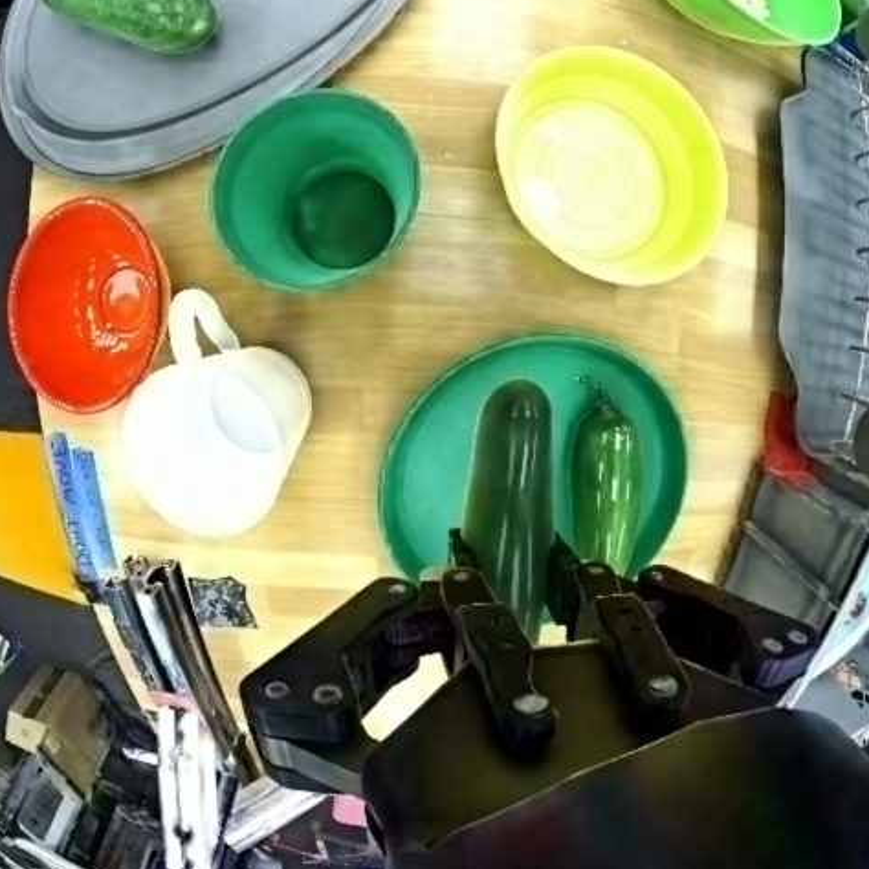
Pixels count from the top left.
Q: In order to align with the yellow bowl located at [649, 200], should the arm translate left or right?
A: right
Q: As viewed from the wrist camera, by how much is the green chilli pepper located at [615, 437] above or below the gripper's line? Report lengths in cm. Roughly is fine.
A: up by 3 cm
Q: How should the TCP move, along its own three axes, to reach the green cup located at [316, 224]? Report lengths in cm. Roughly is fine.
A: left by 8 cm, up by 14 cm, forward by 7 cm
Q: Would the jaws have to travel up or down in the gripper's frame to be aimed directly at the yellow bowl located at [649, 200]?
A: up
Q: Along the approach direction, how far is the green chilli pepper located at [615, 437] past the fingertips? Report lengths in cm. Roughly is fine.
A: 5 cm
